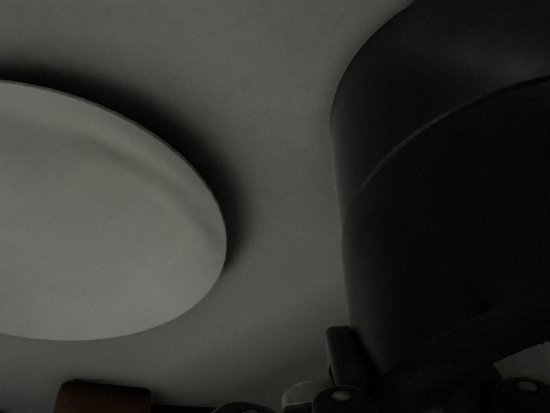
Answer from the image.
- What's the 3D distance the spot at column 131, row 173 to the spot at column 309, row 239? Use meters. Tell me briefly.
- roughly 0.081 metres
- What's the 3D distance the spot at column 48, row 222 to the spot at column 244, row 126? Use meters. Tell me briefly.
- roughly 0.088 metres
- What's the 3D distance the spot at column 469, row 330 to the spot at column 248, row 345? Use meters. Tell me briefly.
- roughly 0.215 metres
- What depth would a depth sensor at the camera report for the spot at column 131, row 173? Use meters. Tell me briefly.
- Looks like 0.217 metres.
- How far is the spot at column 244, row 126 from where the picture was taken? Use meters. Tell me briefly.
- 0.210 metres or so.
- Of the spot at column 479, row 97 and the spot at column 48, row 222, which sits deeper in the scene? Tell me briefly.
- The spot at column 48, row 222 is the farther one.
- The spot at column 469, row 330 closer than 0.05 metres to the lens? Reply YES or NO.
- NO
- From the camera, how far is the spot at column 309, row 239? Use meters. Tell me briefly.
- I'd say 0.257 metres.
